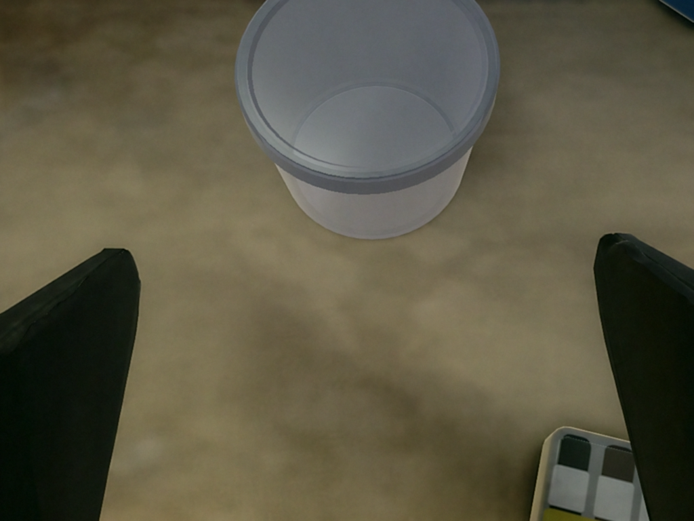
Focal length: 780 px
Q1. Pixel column 69, row 170 — depth?
A1. From the lens, pixel column 69, row 170 is about 236 mm away.

Q2. Which sits in front relative to the camera, pixel column 584, row 458 or pixel column 16, row 220?
A2. Between pixel column 584, row 458 and pixel column 16, row 220, the lens is nearest to pixel column 584, row 458.

Q3. How far away from the viewer does pixel column 115, row 88 sit?
A3. Relative to the camera, pixel column 115, row 88 sits at a depth of 245 mm.

Q4. distance camera pixel column 26, row 111
A4. Pixel column 26, row 111 lies at roughly 245 mm from the camera.

Q5. What's the length of the vector from pixel column 584, row 458 to pixel column 146, row 327?
A5. Measured in 3D, the distance from pixel column 584, row 458 to pixel column 146, row 327 is 119 mm.

Q6. I want to know how far pixel column 351, row 472 is from the camera.
A6. The depth at pixel column 351, row 472 is 198 mm.

Q7. From the camera, how far is pixel column 146, row 327?
A7. The depth at pixel column 146, row 327 is 216 mm.

Q8. distance from pixel column 115, row 88 to pixel column 351, row 472?
A8. The 3D distance between pixel column 115, row 88 and pixel column 351, row 472 comes to 139 mm.

